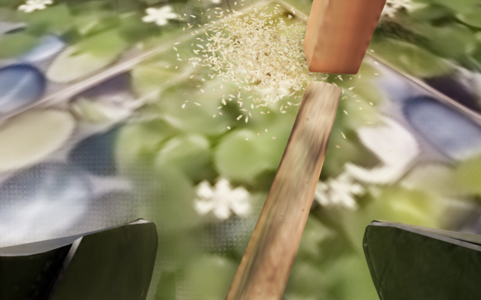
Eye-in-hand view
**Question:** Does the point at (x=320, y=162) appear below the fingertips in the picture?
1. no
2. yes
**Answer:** 1

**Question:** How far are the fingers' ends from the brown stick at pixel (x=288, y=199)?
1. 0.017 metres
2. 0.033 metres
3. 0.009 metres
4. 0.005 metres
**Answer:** 2

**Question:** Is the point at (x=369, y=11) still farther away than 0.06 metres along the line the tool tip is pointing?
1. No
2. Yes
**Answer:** 2

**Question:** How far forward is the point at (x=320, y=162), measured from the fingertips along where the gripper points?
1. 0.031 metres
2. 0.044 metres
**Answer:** 2

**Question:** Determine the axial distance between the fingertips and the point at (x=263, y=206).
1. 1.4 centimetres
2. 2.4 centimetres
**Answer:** 2

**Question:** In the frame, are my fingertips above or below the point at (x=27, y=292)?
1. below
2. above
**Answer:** 2

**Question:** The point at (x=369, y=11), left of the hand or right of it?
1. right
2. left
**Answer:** 1

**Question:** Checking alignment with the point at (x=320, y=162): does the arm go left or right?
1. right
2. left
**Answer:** 1

